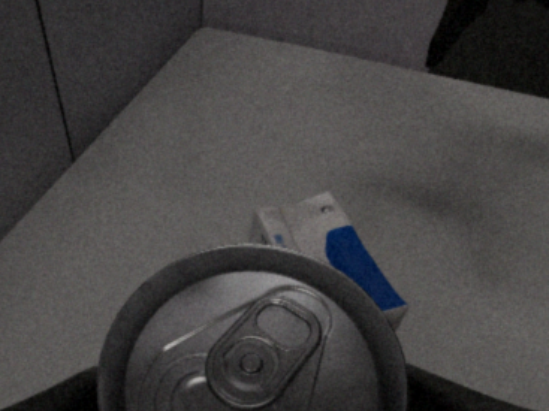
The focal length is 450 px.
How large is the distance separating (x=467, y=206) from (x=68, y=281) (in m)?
0.435

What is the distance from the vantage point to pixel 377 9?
70.9 centimetres

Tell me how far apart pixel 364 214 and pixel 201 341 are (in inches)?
17.24

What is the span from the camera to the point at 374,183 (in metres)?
0.547

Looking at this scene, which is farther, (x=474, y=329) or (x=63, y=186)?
(x=63, y=186)

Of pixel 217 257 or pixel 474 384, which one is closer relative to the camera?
pixel 217 257

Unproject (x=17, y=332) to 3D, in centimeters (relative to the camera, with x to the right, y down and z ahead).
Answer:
(-21.3, 10.6, 35.7)

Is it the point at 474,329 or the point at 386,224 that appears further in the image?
the point at 386,224

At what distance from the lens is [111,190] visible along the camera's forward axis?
484 millimetres

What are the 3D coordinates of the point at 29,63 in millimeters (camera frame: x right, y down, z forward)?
(-223, -129, 394)

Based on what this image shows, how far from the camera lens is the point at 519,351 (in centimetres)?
41.2

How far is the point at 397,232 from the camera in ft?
1.623

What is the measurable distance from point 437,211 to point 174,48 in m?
0.459

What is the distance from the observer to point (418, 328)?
41.5 centimetres

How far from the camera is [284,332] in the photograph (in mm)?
87

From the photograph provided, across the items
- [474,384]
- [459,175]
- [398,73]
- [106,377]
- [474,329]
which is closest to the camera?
[106,377]

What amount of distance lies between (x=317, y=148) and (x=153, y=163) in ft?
0.676

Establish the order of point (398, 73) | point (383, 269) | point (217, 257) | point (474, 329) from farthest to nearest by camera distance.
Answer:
point (398, 73)
point (383, 269)
point (474, 329)
point (217, 257)

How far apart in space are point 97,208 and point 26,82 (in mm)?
139

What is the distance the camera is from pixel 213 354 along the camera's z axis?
3.18 inches

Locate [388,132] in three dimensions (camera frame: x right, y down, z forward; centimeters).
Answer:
(15.1, -9.8, 62.4)

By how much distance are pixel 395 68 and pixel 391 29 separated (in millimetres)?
61

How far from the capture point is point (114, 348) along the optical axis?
8.1cm
